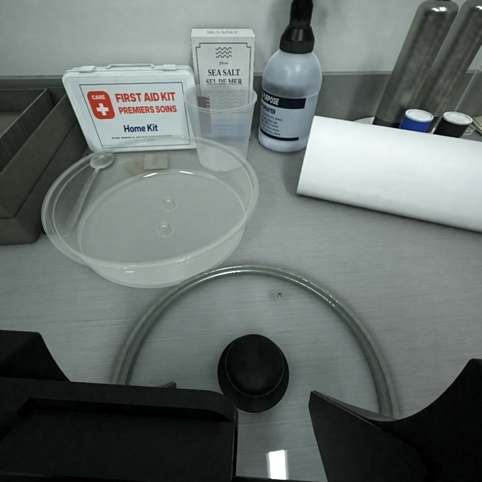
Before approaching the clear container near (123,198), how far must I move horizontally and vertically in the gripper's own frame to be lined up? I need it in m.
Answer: 0.193 metres to the left, 0.056 metres up
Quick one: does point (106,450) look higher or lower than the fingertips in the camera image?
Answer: lower
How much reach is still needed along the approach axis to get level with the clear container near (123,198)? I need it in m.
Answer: 0.285 metres
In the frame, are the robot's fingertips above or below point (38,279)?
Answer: below
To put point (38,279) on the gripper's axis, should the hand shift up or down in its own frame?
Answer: down
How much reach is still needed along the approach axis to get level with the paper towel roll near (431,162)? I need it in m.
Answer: 0.241 metres
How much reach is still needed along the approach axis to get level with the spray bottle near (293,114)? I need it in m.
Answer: 0.387 metres
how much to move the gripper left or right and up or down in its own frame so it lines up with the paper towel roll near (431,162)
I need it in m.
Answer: 0.229 metres to the right, 0.112 metres up
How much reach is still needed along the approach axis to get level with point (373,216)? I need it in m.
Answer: 0.277 metres
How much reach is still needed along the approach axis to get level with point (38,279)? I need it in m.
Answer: 0.156 metres
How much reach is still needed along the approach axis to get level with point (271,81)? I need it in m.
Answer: 0.379 metres
